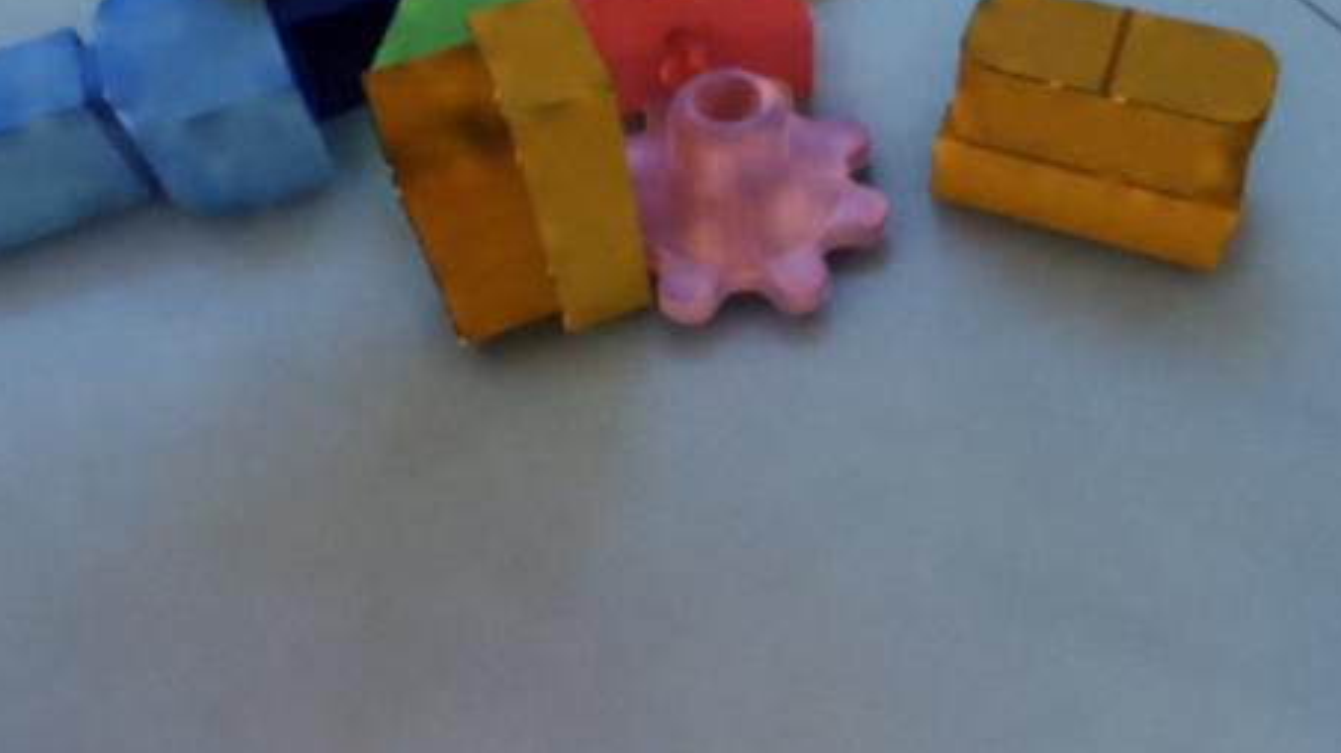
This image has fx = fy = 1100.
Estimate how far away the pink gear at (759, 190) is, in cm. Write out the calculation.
Real span ≈ 5.1 cm
Edge pixels: (737, 68), (780, 307)
Span in the image = √((780 - 737)² + (307 - 68)²) = 243 px
Depth = focal length · real span / span in the image = 1100 · 5.1 / 243 = 23.1 cm
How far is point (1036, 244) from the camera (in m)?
0.240
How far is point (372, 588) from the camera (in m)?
0.196
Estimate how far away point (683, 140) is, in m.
0.223
